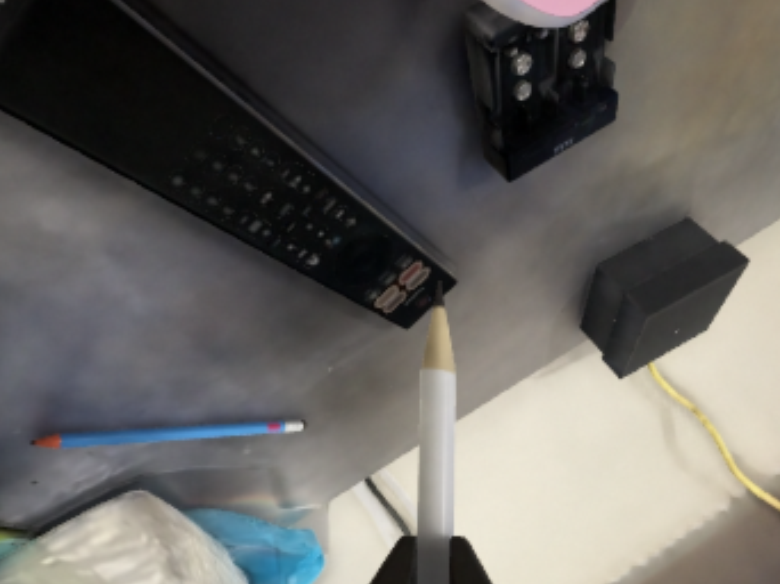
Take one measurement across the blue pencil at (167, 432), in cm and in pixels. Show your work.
True size ≈ 15.3 cm
Endpoints: (30, 443), (305, 423)
Apparent size = √((305 − 30)² + (443 − 423)²) = 276 px
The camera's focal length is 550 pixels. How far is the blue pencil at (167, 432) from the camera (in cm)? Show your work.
Depth = focal length × true size / apparent size = 550 × 15.3 / 276 = 30.5 cm
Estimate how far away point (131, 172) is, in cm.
18.4
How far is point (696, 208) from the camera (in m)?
0.457
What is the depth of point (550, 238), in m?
0.377
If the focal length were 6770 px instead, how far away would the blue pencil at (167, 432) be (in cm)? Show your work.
Depth = focal length × true size / apparent size = 6770 × 15.3 / 276 = 375.3 cm
